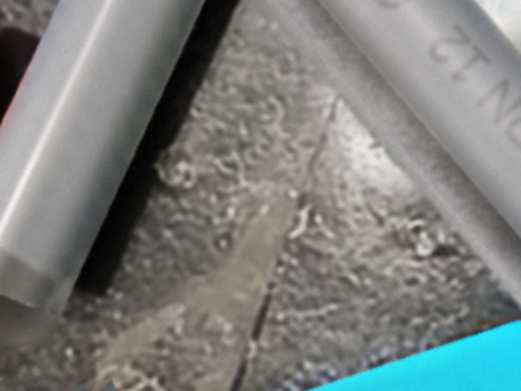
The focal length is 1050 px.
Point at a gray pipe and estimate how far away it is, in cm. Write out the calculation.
Pixel: (81, 118)
Endpoints: (41, 38), (162, 93)
Apparent size = sqrt((162 - 41)**2 + (93 - 38)**2) = 133 px
True size ~ 2.7 cm
Depth = focal length * true size / apparent size = 1050 * 2.7 / 133 = 21.3 cm
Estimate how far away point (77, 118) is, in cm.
21.4
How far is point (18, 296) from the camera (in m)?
0.211
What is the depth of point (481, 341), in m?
0.232
